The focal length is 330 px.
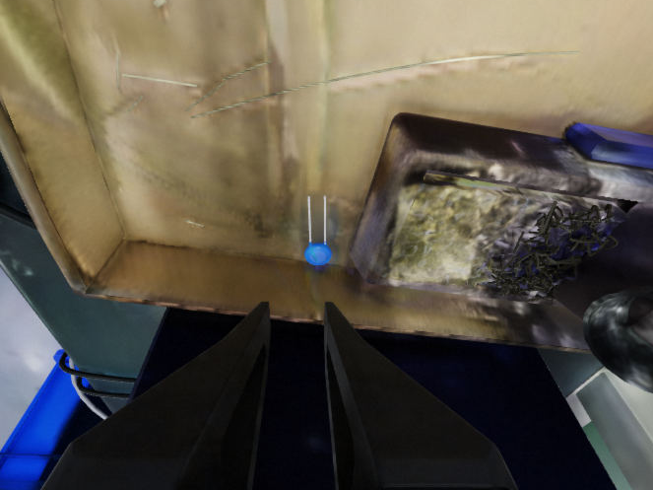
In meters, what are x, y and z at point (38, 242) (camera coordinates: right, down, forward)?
(-0.149, -0.002, 0.163)

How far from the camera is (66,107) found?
10.9cm

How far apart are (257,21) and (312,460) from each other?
0.15 meters

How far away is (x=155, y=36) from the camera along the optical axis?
102 mm

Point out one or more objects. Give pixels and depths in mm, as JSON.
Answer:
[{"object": "blue block", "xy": [611, 142], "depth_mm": 115}, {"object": "blue varistor", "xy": [323, 252], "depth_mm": 163}]

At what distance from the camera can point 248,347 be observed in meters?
0.09

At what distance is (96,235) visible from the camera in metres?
0.14

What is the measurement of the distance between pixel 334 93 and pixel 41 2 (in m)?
0.09

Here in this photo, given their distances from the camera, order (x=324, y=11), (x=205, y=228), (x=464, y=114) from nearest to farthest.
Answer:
(x=324, y=11), (x=464, y=114), (x=205, y=228)

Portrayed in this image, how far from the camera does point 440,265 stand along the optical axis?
145 mm

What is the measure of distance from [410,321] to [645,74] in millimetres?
127

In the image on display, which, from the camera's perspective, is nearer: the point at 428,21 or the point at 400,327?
the point at 428,21

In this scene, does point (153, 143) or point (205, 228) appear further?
point (205, 228)

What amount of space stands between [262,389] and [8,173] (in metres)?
0.14

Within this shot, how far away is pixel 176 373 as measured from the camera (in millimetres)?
69

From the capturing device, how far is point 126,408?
0.188ft

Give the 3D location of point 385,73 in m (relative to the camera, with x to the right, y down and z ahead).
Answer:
(0.020, -0.059, 0.113)

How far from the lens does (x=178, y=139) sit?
0.12m
